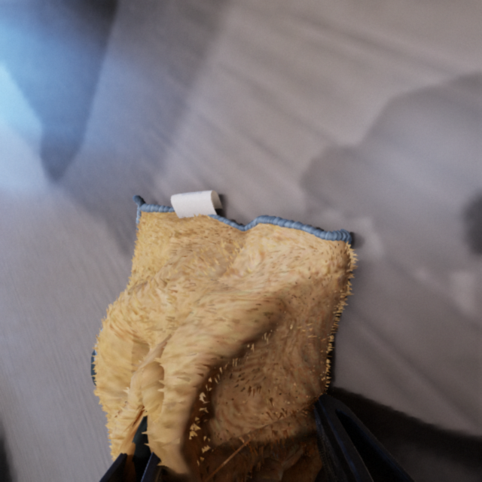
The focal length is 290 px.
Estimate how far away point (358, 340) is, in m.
0.090
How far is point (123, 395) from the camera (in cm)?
9.6
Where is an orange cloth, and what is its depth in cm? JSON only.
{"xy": [221, 390], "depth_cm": 7.1}
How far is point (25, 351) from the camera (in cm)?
31.9
